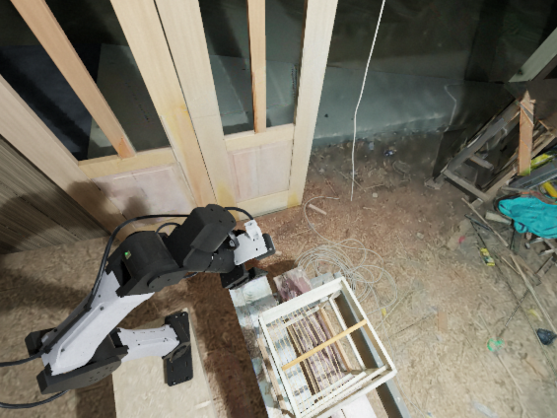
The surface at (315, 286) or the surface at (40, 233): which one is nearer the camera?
surface at (315, 286)
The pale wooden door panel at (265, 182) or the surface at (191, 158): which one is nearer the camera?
surface at (191, 158)
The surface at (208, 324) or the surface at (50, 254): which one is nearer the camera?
surface at (208, 324)
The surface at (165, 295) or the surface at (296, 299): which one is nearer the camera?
surface at (296, 299)
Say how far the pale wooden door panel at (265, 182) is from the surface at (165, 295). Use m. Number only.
0.83
